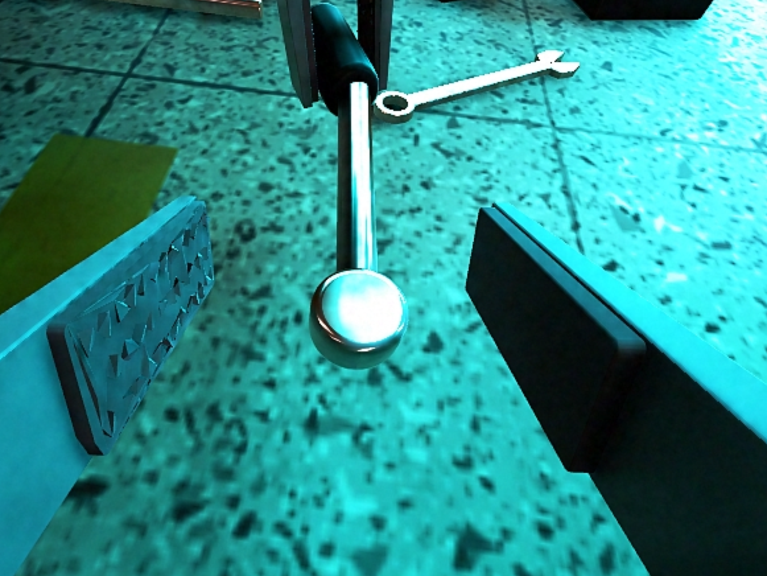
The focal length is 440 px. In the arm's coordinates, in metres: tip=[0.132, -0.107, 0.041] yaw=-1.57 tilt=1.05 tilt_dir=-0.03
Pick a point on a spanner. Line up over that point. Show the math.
Spanner: pixel (544, 68)
Where the gripper would land: (336, 293)
Offset right in the picture ≈ 0.157 m
Offset up in the picture ≈ 0.277 m
Picture right, in the arm's axes = (cos(yaw), sin(yaw)) = (cos(-1.57), sin(-1.57)) = (0.001, -1.000)
Picture up, in the arm's axes = (-sin(yaw), cos(yaw)) = (1.000, 0.001)
Move = offset right × picture right + offset up × picture up = 0.157 × (0.001, -1.000) + 0.277 × (1.000, 0.001) = (0.277, -0.157) m
New position = tip + move = (0.132, -0.107) + (0.277, -0.157) = (0.409, -0.264) m
Distance to move = √(0.277² + (-0.157)²) = 0.318 m
Lined up already (within 0.02 m)? 0.318 ≥ 0.02, so no
